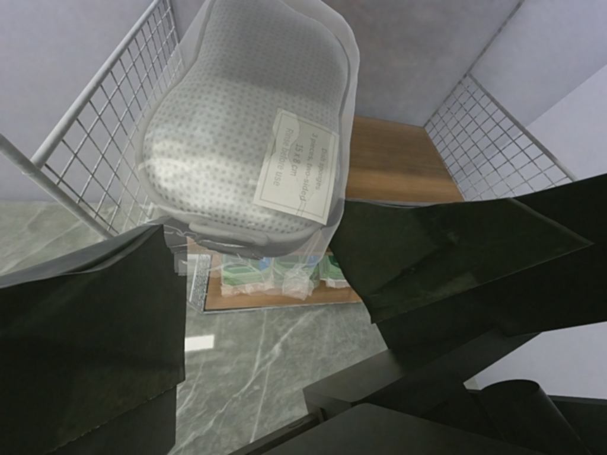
Please report how much more distance separates the camera from the shelf at pixel (399,166) than from the grey wrapped pack at pixel (240,178). No need to be exact.
Answer: approx. 16 cm
The shelf at pixel (399,166) is how far from the grey wrapped pack at pixel (240,178)? No need to be exact.
Answer: approx. 21 cm
Tell me the distance between the camera and the spot at pixel (177,276). No need to be exact.
Answer: approx. 7 cm
How far does the spot at pixel (66,40) sit from the spot at pixel (0,98)? No need to be exact.
Answer: approx. 12 cm
From where this photo was taken, how far away is the spot at pixel (276,382)? No need to be exact.
Answer: approx. 31 cm
How far off is the spot at pixel (66,40) from whoever took this picture? No need to be exact.
Answer: approx. 19 cm
What distance separates the spot at pixel (0,98) from the camera? No need to be exact.
Answer: approx. 22 cm
Guess how far the spot at pixel (60,138) is from the lens. No need to be exact.
Answer: approx. 8 cm
